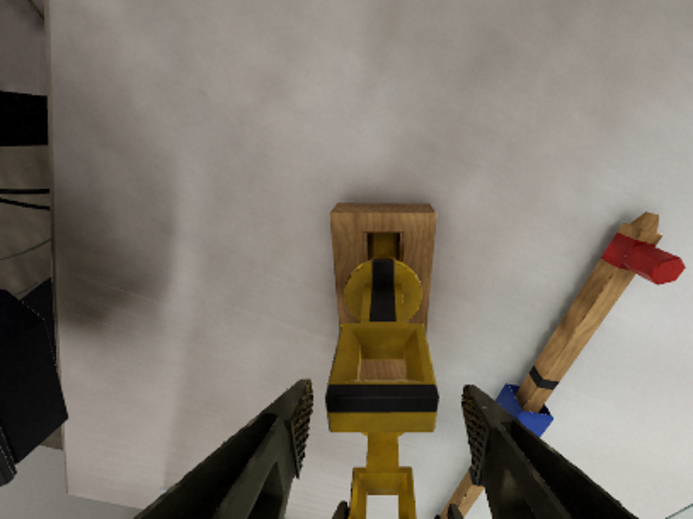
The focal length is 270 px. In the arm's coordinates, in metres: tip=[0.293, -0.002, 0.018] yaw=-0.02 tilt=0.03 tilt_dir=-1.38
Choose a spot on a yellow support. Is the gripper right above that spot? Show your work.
Yellow support: at (383, 285)
Where the gripper would land: (387, 359)
Offset right in the picture ≈ -0.002 m
Offset up in the picture ≈ 0.014 m
Picture right, in the arm's axes = (cos(yaw), sin(yaw)) = (cos(-0.02), sin(-0.02)) = (1.000, -0.020)
Picture up, in the arm's axes = (-sin(yaw), cos(yaw)) = (0.020, 1.000)
Move = offset right * picture right + offset up * picture up = -0.002 * (1.000, -0.020) + 0.014 * (0.020, 1.000) = (-0.002, 0.014) m
Target = tip + move = (0.293, -0.002) + (-0.002, 0.014) = (0.291, 0.012) m
Distance to move = sqrt((-0.002)^2 + 0.014^2) = 0.014 m
Lined up (within 0.02 m)? 0.014 < 0.02, so yes
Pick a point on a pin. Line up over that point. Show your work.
Pin: at (644, 264)
Where the gripper would land: (387, 359)
Offset right in the picture ≈ 0.154 m
Offset up in the picture ≈ 0.019 m
Picture right, in the arm's axes = (cos(yaw), sin(yaw)) = (cos(-0.02), sin(-0.02)) = (1.000, -0.020)
Picture up, in the arm's axes = (-sin(yaw), cos(yaw)) = (0.020, 1.000)
Move = offset right * picture right + offset up * picture up = 0.154 * (1.000, -0.020) + 0.019 * (0.020, 1.000) = (0.154, 0.016) m
Target = tip + move = (0.293, -0.002) + (0.154, 0.016) = (0.447, 0.014) m
Distance to move = sqrt(0.154^2 + 0.016^2) = 0.155 m
Lined up to begin with (within 0.02 m)? 0.155 >= 0.02, so no
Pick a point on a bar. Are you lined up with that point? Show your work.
Bar: at (547, 370)
Where the gripper would land: (387, 359)
Offset right in the picture ≈ 0.131 m
Offset up in the picture ≈ -0.083 m
Picture right, in the arm's axes = (cos(yaw), sin(yaw)) = (cos(-0.02), sin(-0.02)) = (1.000, -0.020)
Picture up, in the arm's axes = (-sin(yaw), cos(yaw)) = (0.020, 1.000)
Move = offset right * picture right + offset up * picture up = 0.131 * (1.000, -0.020) + (-0.083) * (0.020, 1.000) = (0.129, -0.086) m
Target = tip + move = (0.293, -0.002) + (0.129, -0.086) = (0.422, -0.088) m
Distance to move = sqrt(0.129^2 + (-0.086)^2) = 0.155 m
Lined up (within 0.02 m)? 0.155 >= 0.02, so no
